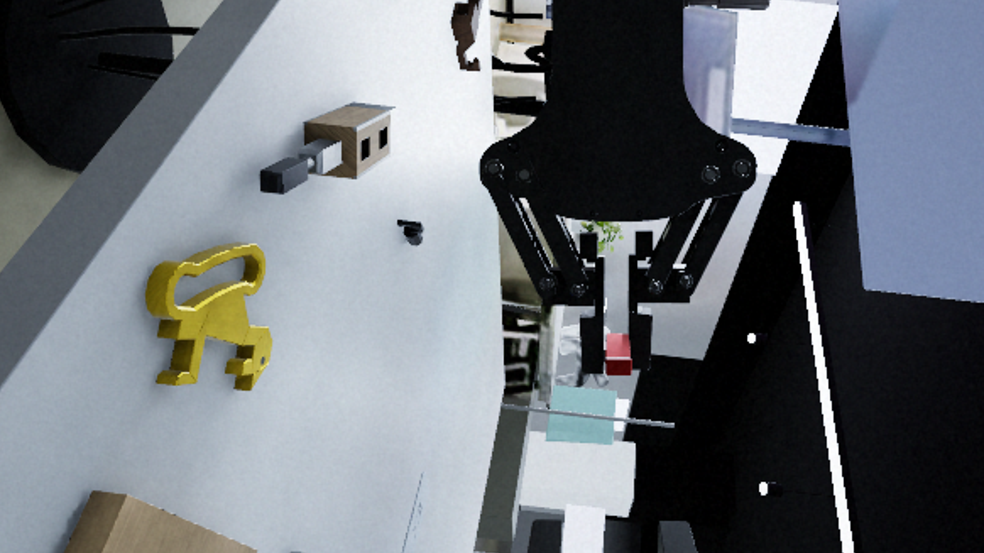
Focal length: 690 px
Operator: Operator here: in the gripper camera, should I jog up or down to aim at the wooden block at column 328, row 146? Reply in plain English.
Robot: Up from the camera's view.
Operator: Operator here: in the gripper camera, should I jog up or down to aim at the spot at pixel column 359, row 137? Reply in plain English.
Robot: Up from the camera's view.
Operator: Operator here: in the gripper camera, should I jog up or down to aim at the spot at pixel column 688, row 173? Reply in plain English.
Robot: Up from the camera's view.
Operator: how far do the fingers have to go forward to get to the wooden block at column 328, row 146
Reply in plain English.
Robot: Still 203mm.
